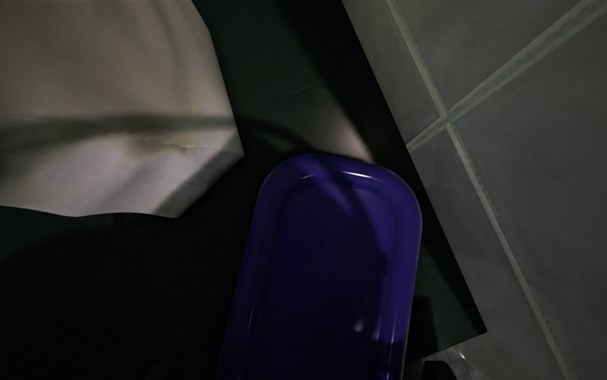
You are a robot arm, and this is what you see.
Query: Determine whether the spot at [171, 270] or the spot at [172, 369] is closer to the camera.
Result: The spot at [172, 369]
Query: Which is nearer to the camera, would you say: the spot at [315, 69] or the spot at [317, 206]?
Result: The spot at [317, 206]
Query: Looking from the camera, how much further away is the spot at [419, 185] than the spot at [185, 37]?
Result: Roughly 2.4 centimetres
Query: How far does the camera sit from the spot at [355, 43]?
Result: Roughly 13.3 centimetres
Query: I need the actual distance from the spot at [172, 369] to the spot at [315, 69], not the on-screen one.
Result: Roughly 14.0 centimetres
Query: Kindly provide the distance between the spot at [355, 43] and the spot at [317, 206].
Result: Roughly 9.3 centimetres
